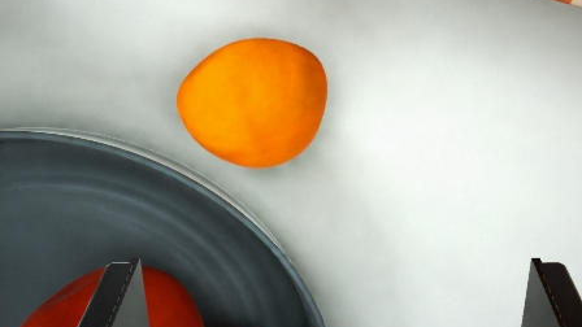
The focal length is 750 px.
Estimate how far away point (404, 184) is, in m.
0.336
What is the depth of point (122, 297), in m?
0.151
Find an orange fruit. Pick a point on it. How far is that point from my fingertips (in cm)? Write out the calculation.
Where the fingertips would meet: pixel (335, 265), depth ≈ 18.2 cm
Orange fruit: pixel (222, 112), depth ≈ 27.1 cm
Ahead = object depth - fingertip depth = 27.1 - 18.2 = 8.9 cm
Right of the fingertips ≈ -4.0 cm
Down from the fingertips ≈ -4.3 cm
Total distance = sqrt(ahead^2 + right^2 + down^2) = sqrt(8.9^2 + (-4.0)^2 + (-4.3)^2) = 10.7 cm
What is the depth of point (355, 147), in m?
0.328
